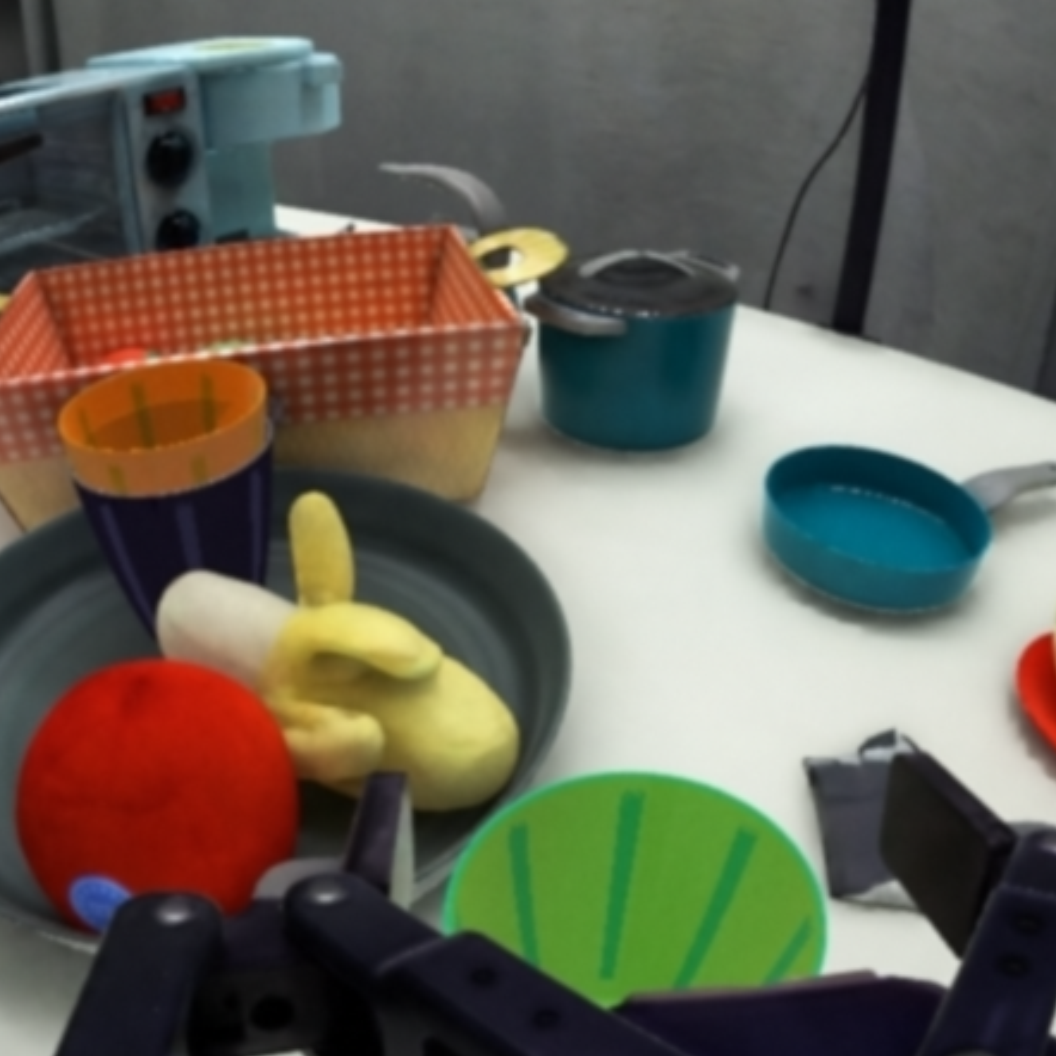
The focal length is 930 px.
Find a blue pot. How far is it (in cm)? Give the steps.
Pixel: (686, 359)
Edge pixels: (537, 364), (724, 379)
Span in pixels = sqrt((724 - 537)^2 + (379 - 364)^2) = 188 px
Actual span ≈ 10.4 cm
Depth = focal length * actual span / span in pixels = 930 * 10.4 / 188 = 51.4 cm
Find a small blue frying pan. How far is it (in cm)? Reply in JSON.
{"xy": [849, 545], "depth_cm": 42.2}
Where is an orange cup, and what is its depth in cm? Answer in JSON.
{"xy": [223, 400], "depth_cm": 36.0}
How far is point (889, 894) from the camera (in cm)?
25.8
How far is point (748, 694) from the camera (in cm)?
34.4
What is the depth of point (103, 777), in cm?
21.3
